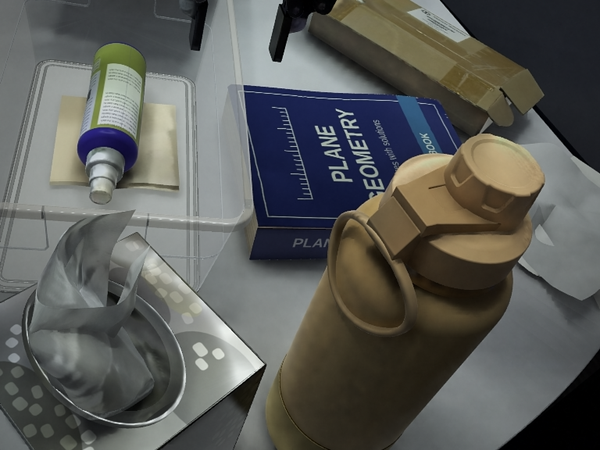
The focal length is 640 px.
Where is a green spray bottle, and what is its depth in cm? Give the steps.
Location: (116, 132)
Edge pixels: (86, 101), (142, 110)
Span in the image = sqrt((142 - 86)**2 + (110 - 101)**2) = 57 px
Real span ~ 4.9 cm
Distance = focal length * real span / span in the image = 640 * 4.9 / 57 = 55.0 cm
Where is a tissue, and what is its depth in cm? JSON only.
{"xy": [82, 341], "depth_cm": 26.4}
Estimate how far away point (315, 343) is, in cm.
35.7
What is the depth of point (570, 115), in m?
1.963
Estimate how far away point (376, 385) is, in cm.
33.6
